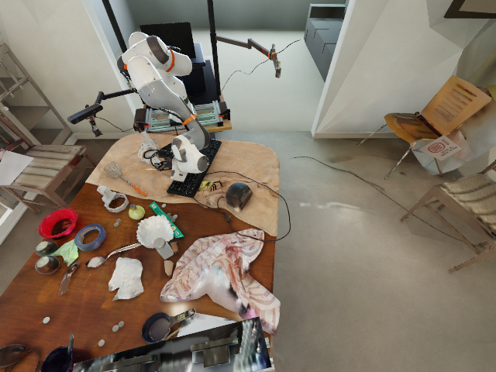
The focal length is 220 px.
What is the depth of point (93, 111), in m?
1.120
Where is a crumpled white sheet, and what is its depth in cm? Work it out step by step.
Pixel: (130, 267)
Opposite edges: (124, 258), (126, 299)
Span in the image = √((126 - 124)² + (299 - 258)²) = 41 px
Physical span ≈ 15.5 cm
Depth = focal length · physical span / span in the image = 220 · 15.5 / 41 = 83.2 cm
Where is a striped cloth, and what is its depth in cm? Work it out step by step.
Pixel: (203, 263)
Opposite edges: (221, 305), (245, 229)
Span in the image = √((245 - 221)² + (305 - 229)²) = 80 px
Physical span ≈ 30.8 cm
Depth = focal length · physical span / span in the image = 220 · 30.8 / 80 = 84.7 cm
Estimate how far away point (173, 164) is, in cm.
100.4
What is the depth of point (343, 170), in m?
2.286
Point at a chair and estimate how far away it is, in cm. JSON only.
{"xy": [46, 168], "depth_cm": 162.8}
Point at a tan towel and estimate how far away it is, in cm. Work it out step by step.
Pixel: (241, 157)
Opposite edges: (209, 168), (278, 196)
Span in the image = √((278 - 209)² + (196 - 168)²) = 74 px
Physical span ≈ 40.7 cm
Depth = focal length · physical span / span in the image = 220 · 40.7 / 74 = 121.0 cm
